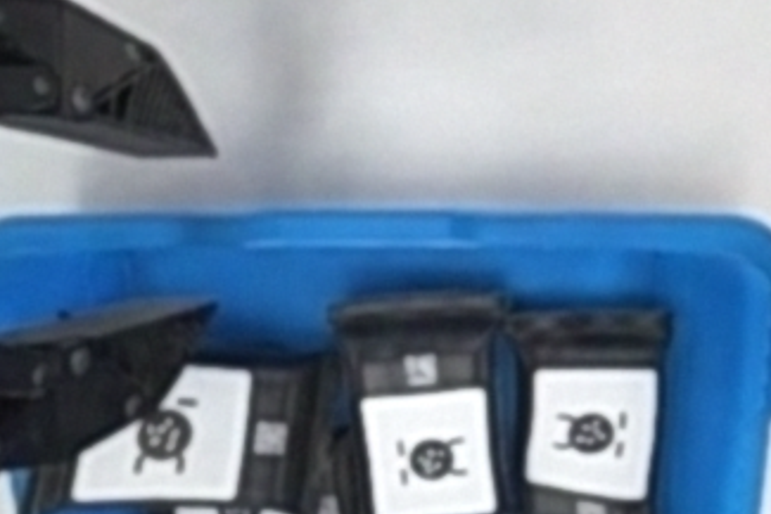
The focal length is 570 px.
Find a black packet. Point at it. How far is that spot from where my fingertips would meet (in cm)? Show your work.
Where the fingertips would meet: pixel (179, 228), depth ≈ 19.0 cm
Black packet: pixel (589, 429), depth ≈ 26.8 cm
Ahead = object depth - fingertip depth = 26.8 - 19.0 = 7.8 cm
Right of the fingertips ≈ 15.7 cm
Down from the fingertips ≈ 9.5 cm
Total distance = sqrt(ahead^2 + right^2 + down^2) = sqrt(7.8^2 + 15.7^2 + 9.5^2) = 19.9 cm
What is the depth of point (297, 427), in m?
0.266
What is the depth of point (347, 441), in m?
0.284
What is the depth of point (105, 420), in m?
0.128
